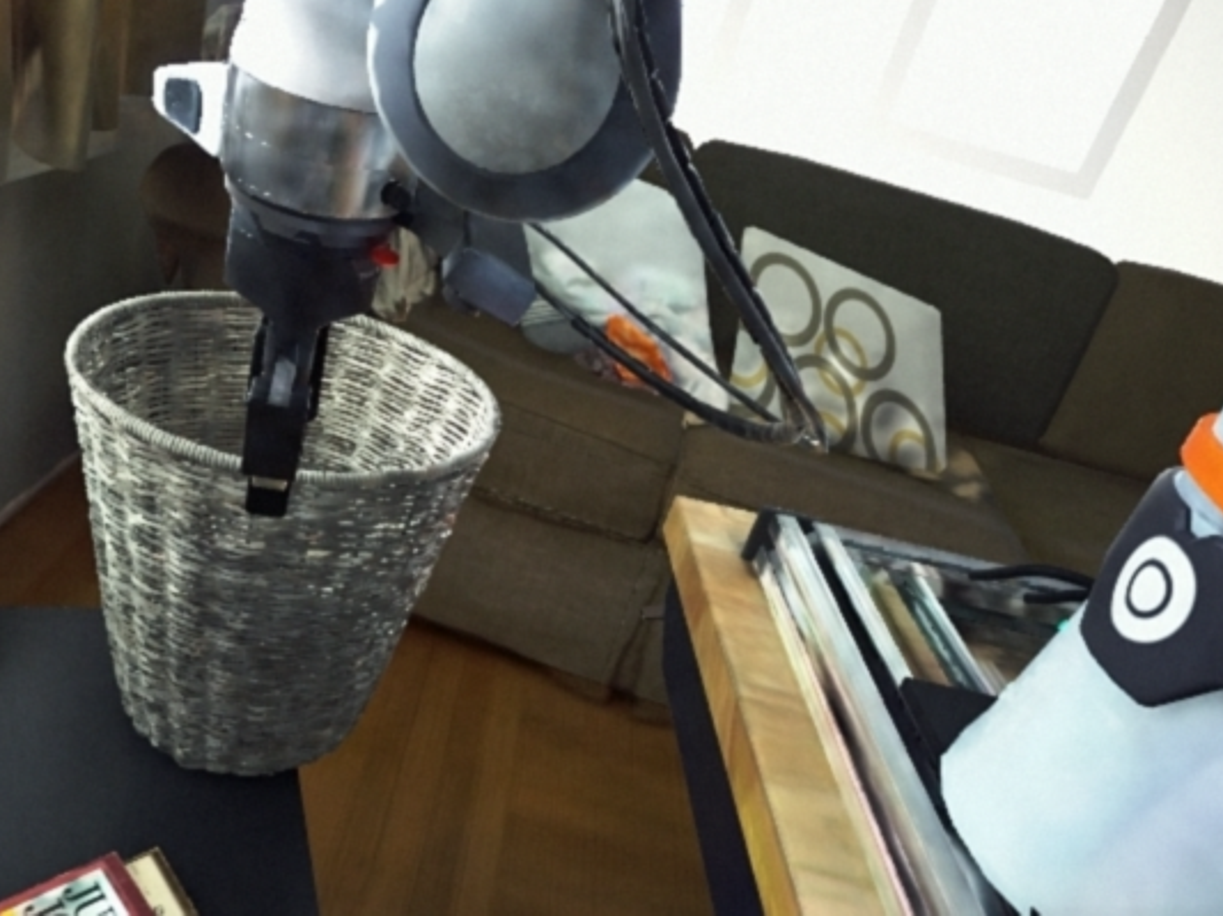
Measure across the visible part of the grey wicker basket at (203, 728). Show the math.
Actual size ~ 23.9 cm
Opposite edges: (96, 552), (465, 496)
Apparent size = sqrt((465 - 96)**2 + (552 - 496)**2) = 373 px
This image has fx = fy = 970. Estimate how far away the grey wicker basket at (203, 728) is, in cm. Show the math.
Depth = focal length * actual size / apparent size = 970 * 23.9 / 373 = 62.2 cm
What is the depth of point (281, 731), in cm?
66.9
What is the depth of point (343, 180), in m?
0.401
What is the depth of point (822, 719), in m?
0.445
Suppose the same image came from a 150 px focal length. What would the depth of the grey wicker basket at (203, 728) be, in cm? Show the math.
Depth = focal length * actual size / apparent size = 150 * 23.9 / 373 = 9.6 cm
